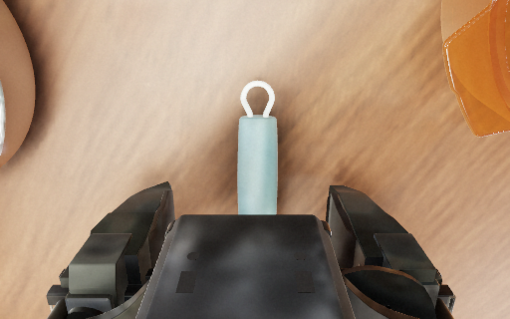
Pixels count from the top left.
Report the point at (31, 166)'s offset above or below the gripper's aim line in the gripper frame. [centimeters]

up: 1.2 centimeters

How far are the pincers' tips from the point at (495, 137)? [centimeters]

9.0 centimeters

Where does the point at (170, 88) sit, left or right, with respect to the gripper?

left

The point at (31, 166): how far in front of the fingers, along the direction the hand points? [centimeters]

1.4 centimeters

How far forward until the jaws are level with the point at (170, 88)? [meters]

0.012 meters

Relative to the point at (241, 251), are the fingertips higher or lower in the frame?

higher

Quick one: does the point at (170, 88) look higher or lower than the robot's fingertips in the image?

higher

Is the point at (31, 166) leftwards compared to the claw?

yes

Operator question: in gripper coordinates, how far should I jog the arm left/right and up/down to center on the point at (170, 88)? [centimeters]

left: 2.8 centimeters, up: 4.3 centimeters

